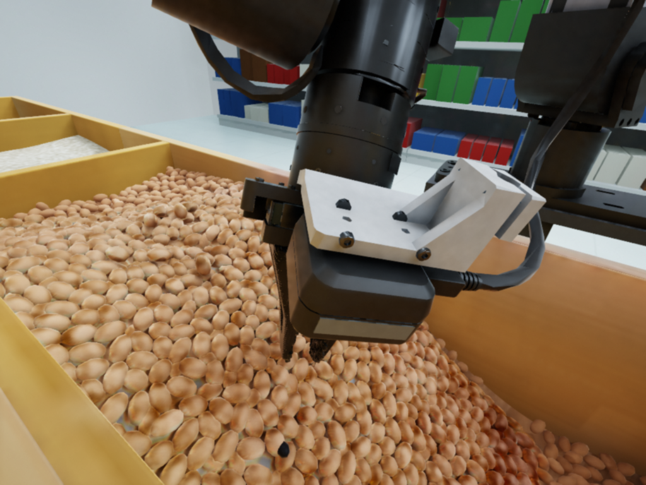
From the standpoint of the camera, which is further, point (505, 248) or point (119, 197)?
point (119, 197)

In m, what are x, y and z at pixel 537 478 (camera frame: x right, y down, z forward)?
(0.175, 0.192, 0.245)

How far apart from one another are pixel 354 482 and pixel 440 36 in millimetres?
261

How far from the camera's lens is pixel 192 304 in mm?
216

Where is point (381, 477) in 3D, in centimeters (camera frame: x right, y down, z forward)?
(3.8, 15.3, 19.6)

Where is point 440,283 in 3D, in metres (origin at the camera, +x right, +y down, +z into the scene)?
(0.040, 0.014, 0.102)

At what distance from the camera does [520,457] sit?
0.838 ft

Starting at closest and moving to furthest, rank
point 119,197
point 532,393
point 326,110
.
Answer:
1. point 326,110
2. point 532,393
3. point 119,197

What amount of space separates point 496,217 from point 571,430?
304 millimetres

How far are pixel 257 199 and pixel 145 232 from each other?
0.563 ft

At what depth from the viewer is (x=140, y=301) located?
0.206m

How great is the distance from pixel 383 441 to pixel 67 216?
376 mm

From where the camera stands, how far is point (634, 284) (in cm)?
19.8

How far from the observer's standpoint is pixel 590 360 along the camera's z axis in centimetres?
23.2

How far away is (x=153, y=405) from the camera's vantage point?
0.563 ft

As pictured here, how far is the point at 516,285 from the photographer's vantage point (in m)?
0.119

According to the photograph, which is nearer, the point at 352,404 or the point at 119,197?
the point at 352,404

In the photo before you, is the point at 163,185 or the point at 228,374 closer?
the point at 228,374

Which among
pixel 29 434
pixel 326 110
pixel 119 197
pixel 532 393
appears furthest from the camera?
pixel 119 197

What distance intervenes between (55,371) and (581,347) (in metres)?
0.327

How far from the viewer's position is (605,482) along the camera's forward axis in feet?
0.791

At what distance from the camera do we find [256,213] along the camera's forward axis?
0.494ft

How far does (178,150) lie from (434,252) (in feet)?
1.386
